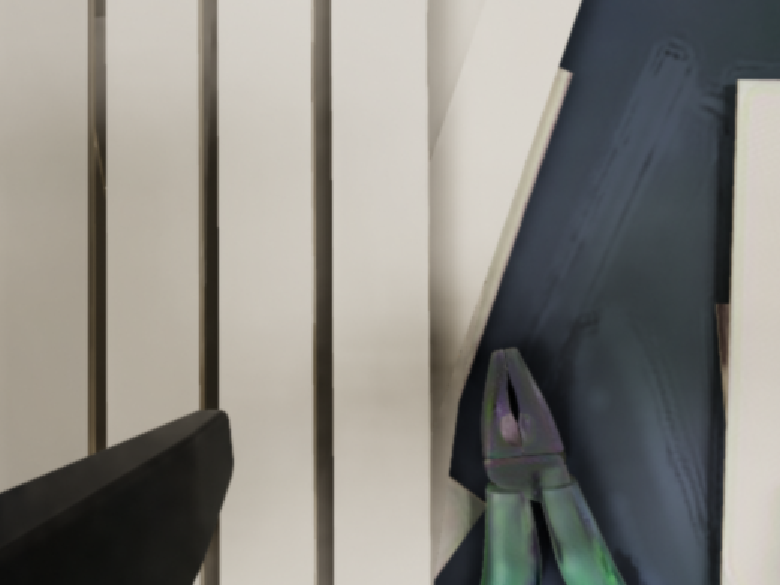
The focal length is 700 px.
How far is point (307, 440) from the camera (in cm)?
19.3
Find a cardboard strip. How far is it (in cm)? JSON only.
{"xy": [385, 338], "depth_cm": 19.2}
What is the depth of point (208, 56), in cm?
21.1
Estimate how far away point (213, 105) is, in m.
0.21
